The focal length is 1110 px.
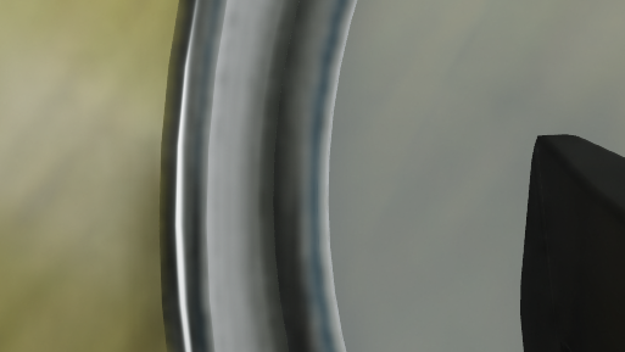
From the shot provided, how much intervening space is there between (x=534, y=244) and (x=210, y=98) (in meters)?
0.023

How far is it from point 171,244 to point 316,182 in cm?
3.8

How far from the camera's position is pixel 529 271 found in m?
0.072

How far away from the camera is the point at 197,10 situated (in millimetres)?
66

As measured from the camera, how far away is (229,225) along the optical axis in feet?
0.259

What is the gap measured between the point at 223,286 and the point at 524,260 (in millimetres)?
20

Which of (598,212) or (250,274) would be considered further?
(250,274)

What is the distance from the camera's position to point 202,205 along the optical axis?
0.067 m

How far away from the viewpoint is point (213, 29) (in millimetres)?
67

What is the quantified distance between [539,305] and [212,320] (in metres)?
0.020

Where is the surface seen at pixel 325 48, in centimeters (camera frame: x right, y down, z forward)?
(0.1, -1.2, 10.3)

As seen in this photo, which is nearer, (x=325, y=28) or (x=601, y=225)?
(x=601, y=225)

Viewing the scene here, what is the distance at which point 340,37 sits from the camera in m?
0.104

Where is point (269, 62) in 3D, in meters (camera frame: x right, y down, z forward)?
(-0.004, -0.010, 0.095)

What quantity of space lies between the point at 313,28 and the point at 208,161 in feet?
0.121

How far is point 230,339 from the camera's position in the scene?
0.076m

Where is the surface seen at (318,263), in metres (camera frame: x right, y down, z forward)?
(0.001, 0.008, 0.103)

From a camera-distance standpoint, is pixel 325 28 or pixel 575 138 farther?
pixel 325 28

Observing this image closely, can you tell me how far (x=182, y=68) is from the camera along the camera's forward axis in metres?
0.066

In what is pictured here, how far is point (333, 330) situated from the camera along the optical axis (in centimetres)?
10.4
